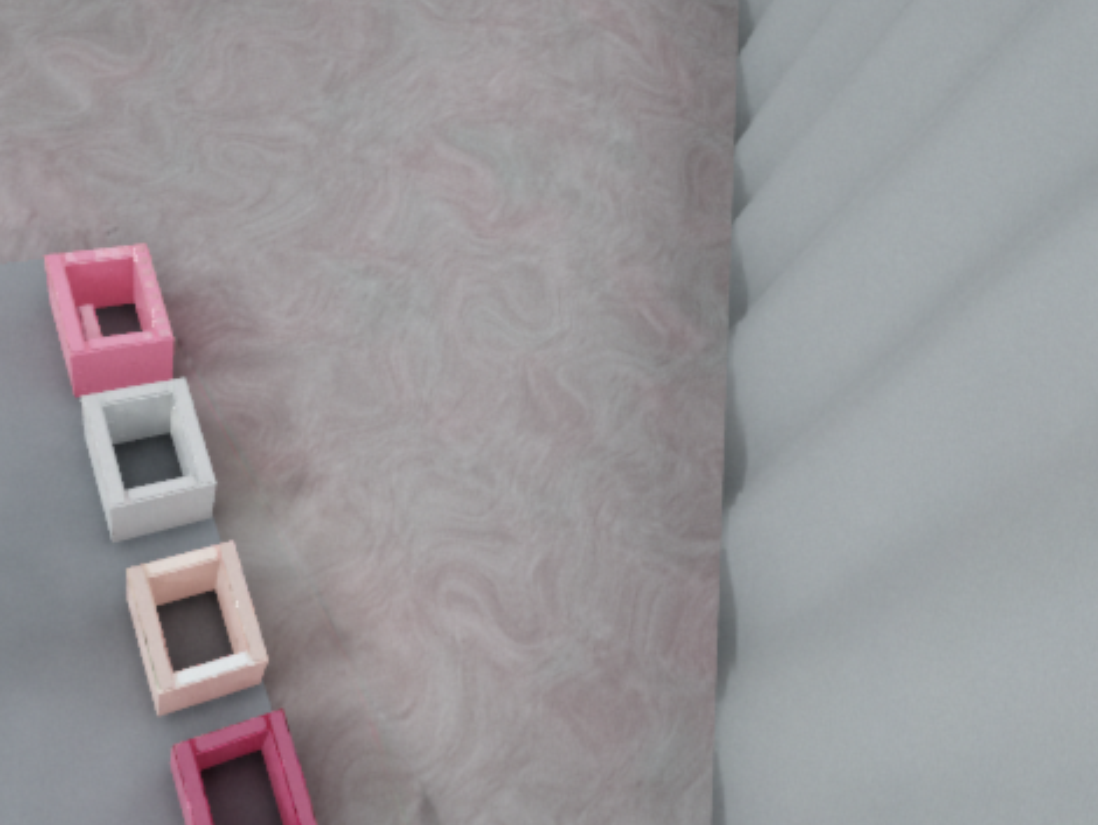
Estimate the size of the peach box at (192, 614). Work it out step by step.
True size ≈ 7.4 cm
Edge pixels: (177, 555), (215, 698)
Size in the image = √((215 - 177)² + (698 - 555)²) = 148 px
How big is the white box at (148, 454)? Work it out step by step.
True size ≈ 7.6 cm
Edge pixels: (132, 386), (167, 527)
Size in the image = √((167 - 132)² + (527 - 386)²) = 145 px
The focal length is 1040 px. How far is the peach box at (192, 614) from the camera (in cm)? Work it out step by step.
Depth = focal length · true size / size in the image = 1040 · 7.4 / 148 = 52.0 cm
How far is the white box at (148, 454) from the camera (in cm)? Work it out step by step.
Depth = focal length · true size / size in the image = 1040 · 7.6 / 145 = 54.5 cm
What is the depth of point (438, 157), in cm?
74.2
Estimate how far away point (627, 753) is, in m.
0.597
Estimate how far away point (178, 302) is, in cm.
61.4
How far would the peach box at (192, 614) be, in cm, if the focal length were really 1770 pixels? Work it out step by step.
Depth = focal length · true size / size in the image = 1770 · 7.4 / 148 = 88.5 cm
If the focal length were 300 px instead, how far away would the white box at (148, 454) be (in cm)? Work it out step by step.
Depth = focal length · true size / size in the image = 300 · 7.6 / 145 = 15.7 cm
